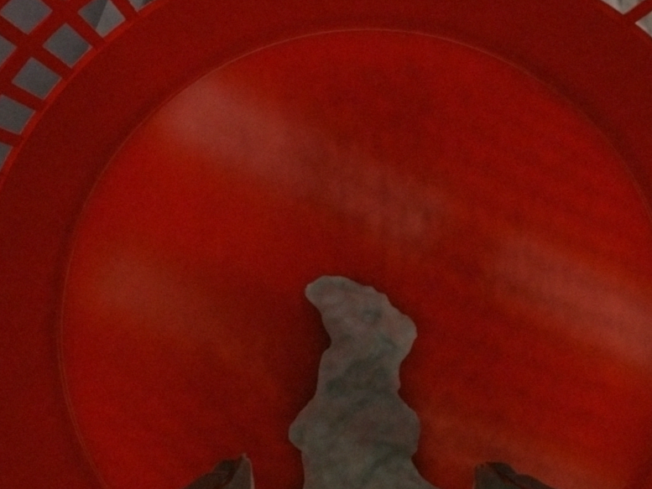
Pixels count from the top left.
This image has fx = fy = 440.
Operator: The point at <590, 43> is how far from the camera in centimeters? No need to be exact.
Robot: 10 cm
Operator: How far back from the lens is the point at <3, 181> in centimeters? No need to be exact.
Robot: 10 cm
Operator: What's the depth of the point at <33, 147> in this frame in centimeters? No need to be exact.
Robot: 10 cm
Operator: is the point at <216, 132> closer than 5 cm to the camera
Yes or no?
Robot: no
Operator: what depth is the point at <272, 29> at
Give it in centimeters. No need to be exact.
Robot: 12 cm
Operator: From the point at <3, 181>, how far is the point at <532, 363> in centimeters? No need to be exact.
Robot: 14 cm
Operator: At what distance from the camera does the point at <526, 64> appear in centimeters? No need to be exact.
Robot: 12 cm
